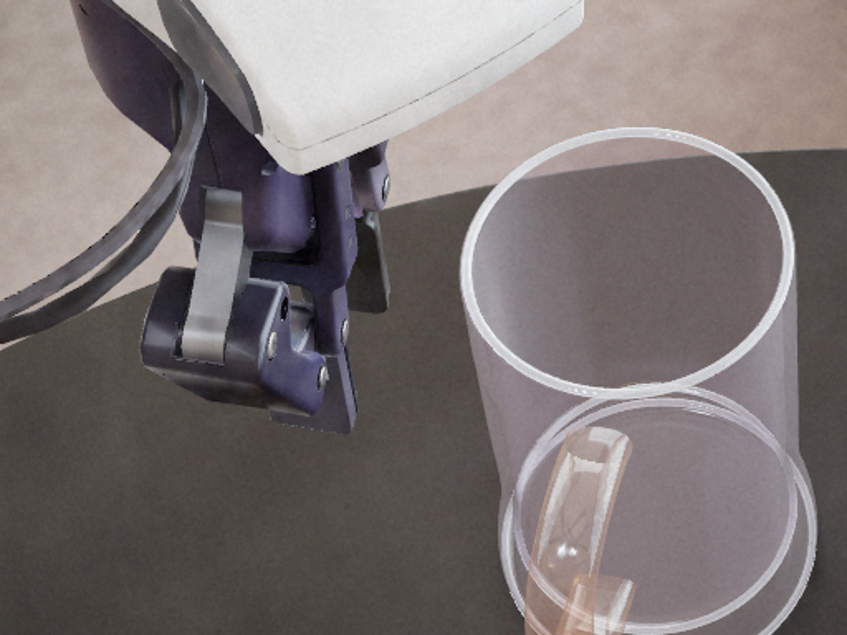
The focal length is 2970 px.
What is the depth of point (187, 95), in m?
0.56
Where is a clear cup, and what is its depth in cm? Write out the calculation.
Location: (655, 238)
Edges: (481, 398), (797, 372)
Apparent size = sqrt((797 - 481)^2 + (398 - 372)^2) = 317 px
Real size ≈ 8.6 cm
Depth = focal length * real size / apparent size = 2970 * 8.6 / 317 = 80.6 cm
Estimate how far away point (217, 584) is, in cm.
91.3
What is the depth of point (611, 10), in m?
1.97
